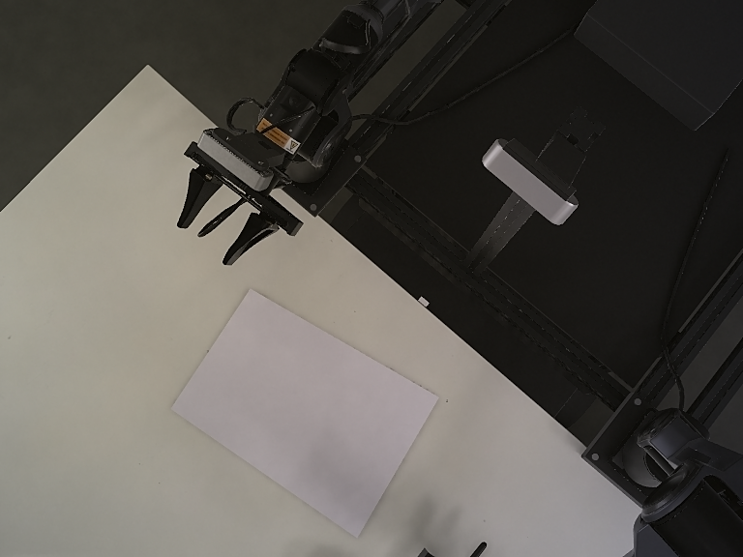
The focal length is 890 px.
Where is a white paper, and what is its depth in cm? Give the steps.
Position in the image: (286, 421)
Edge pixels: (206, 355), (398, 467)
Size in pixels = √((398 − 206)² + (467 − 355)²) = 222 px
Physical size ≈ 29.5 cm
Distance from the camera = focal length × physical size ÷ size in pixels = 890 × 29.5 ÷ 222 = 118.3 cm
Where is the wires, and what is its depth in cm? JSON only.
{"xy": [691, 242], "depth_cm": 128.0}
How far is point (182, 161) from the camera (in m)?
1.25
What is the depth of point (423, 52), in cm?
211.0
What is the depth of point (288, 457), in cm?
117.3
